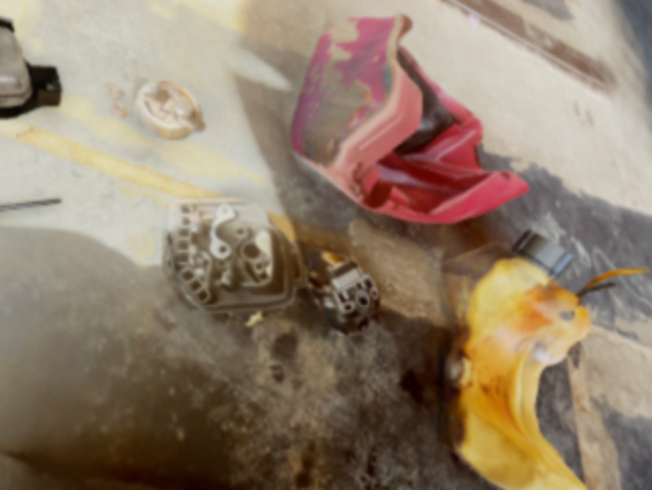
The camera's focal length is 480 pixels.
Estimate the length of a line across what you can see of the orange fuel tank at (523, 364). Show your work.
Physical size ≈ 18.9 cm
Edges: (497, 485), (543, 272)
Apparent size = √((543 − 497)² + (485 − 272)²) = 218 px
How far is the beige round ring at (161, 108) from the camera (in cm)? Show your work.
Physical size ≈ 5.4 cm
Edges: (138, 97), (194, 125)
Apparent size = √((194 − 138)² + (125 − 97)²) = 63 px
Depth = focal length × physical size / apparent size = 480 × 5.4 / 63 = 41.1 cm
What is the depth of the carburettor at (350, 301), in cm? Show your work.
Physical size ≈ 8.5 cm
Edges: (320, 250), (367, 330)
Apparent size = √((367 − 320)² + (330 − 250)²) = 93 px
Depth = focal length × physical size / apparent size = 480 × 8.5 / 93 = 43.9 cm
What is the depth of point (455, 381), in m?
0.467
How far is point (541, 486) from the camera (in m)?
0.377
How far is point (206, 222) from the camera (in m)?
0.401
